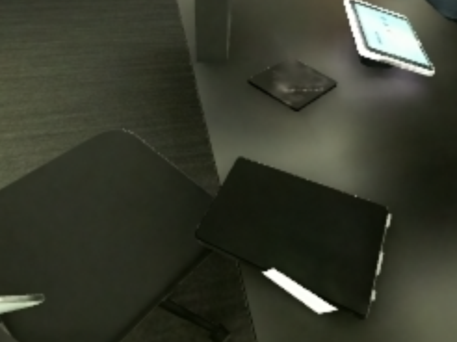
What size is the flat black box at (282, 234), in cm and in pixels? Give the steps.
Physical span ≈ 25.0 cm
Opposite edges: (208, 208), (378, 269)
Apparent span = √((378 − 208)² + (269 − 208)²) = 181 px
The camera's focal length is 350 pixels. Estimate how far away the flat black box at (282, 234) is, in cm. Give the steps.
Depth = focal length × physical span / apparent span = 350 × 25.0 / 181 = 48.3 cm
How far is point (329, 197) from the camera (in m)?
0.540
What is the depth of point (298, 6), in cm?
102.2
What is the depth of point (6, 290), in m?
0.672
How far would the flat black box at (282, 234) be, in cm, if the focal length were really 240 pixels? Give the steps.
Depth = focal length × physical span / apparent span = 240 × 25.0 / 181 = 33.1 cm
